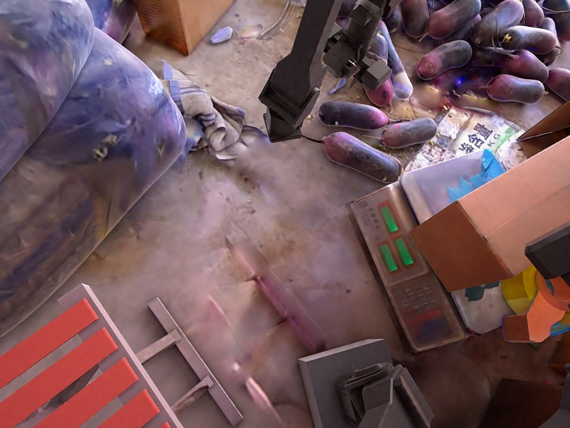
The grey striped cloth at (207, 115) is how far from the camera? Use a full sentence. Relative to the camera, the grey striped cloth at (207, 115) sits at a depth of 777 millimeters.
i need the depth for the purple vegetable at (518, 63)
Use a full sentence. From the look of it, the purple vegetable at (518, 63) is 886 millimeters from the camera.
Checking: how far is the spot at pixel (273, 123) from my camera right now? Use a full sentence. The distance from the camera to the spot at pixel (273, 123) comes out to 668 millimeters.
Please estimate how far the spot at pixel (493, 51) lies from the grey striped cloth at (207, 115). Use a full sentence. The spot at pixel (493, 51) and the grey striped cloth at (207, 115) sit about 745 millimeters from each other.
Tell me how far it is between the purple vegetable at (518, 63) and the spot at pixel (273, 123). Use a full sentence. From the purple vegetable at (518, 63) to the spot at pixel (273, 123) it is 663 millimeters.
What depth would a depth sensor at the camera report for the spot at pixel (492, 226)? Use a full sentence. The distance between the lens and the spot at pixel (492, 226) is 516 millimeters.
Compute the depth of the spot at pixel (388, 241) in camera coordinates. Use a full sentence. The spot at pixel (388, 241) lies at roughly 721 millimeters from the camera.
